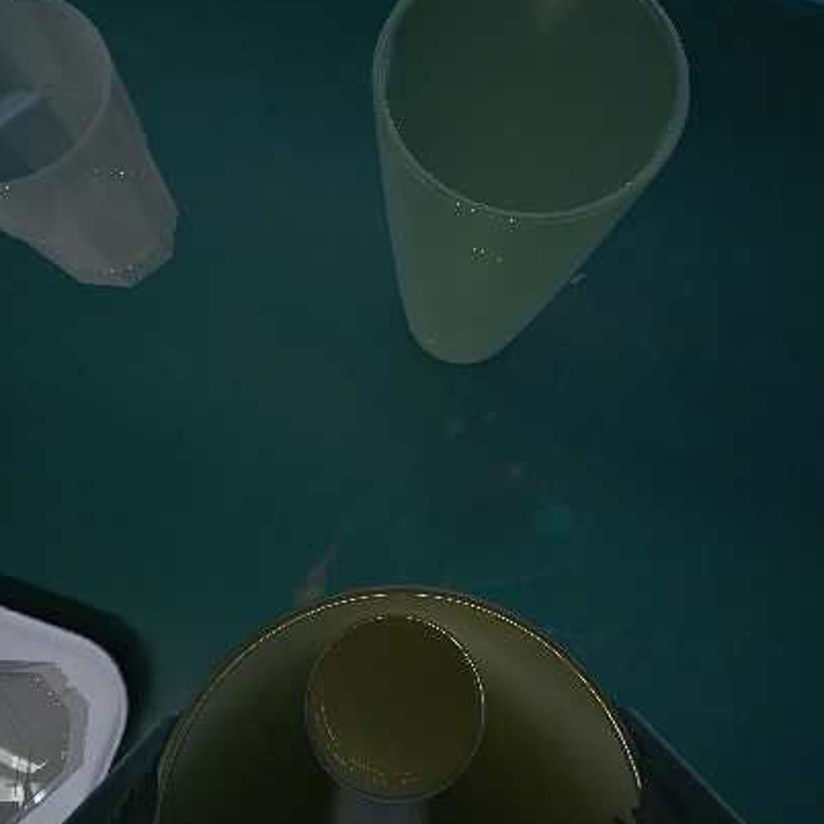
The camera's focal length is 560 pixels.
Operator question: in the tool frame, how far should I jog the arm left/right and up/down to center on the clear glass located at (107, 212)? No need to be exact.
Left: 0.12 meters, then up: 0.07 meters
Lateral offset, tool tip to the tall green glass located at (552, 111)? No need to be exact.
Right: 0.06 meters
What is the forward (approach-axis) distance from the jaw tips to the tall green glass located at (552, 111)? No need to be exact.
0.17 meters
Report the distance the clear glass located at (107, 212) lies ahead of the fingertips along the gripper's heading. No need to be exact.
0.19 meters
